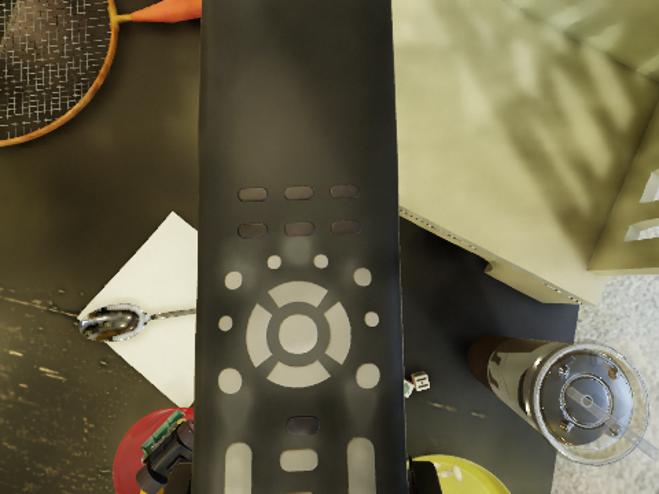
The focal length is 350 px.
Of the orange badminton racket at [157, 13] and the spot at pixel [429, 70], the one in front from the camera's view is the spot at pixel [429, 70].
The distance between the lens and the spot at pixel [55, 13] is 46 cm.
Looking at the silver spoon at [113, 324] and the drinking straw at [648, 449], the one further back is the silver spoon.
In this image, the depth of the spot at pixel [10, 358] is roughly 41 cm.
Seen from the camera, of the spot at pixel [478, 115] and the spot at pixel [353, 17] the further one is the spot at pixel [478, 115].
